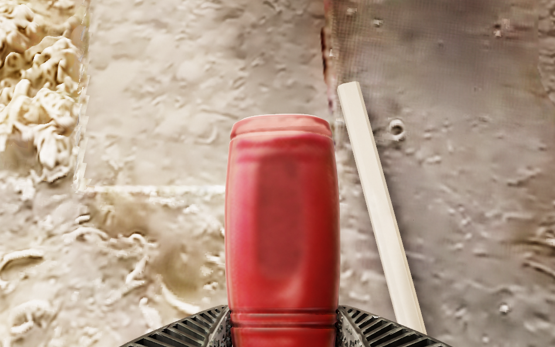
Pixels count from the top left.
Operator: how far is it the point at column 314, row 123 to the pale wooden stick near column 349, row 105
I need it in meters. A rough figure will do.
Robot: 0.09 meters.
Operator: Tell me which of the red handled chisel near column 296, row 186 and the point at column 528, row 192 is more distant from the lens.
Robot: The point at column 528, row 192.
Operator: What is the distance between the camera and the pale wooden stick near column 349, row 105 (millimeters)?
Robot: 258 millimeters.
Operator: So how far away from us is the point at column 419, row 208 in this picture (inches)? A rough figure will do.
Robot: 10 inches.
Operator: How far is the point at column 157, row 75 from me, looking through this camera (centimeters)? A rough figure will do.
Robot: 27 centimeters.
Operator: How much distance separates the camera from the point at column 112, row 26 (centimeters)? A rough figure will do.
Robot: 28 centimeters.
